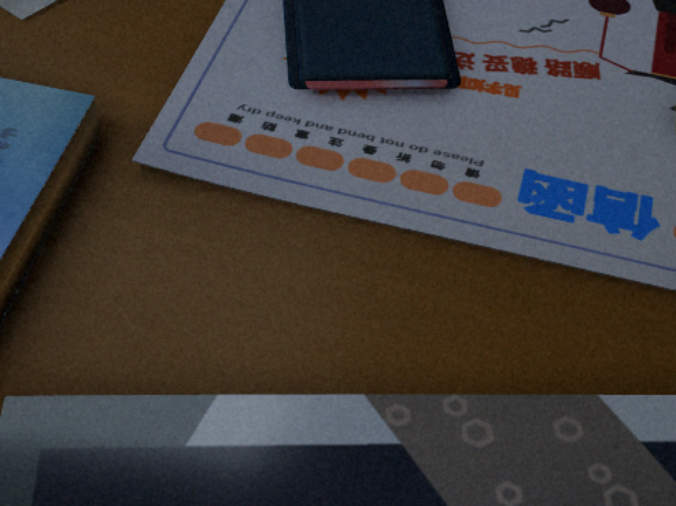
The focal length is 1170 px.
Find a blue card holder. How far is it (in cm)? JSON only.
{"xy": [353, 45], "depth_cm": 44.1}
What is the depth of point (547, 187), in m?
0.40
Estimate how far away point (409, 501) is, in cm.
29.6
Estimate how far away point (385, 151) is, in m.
0.41
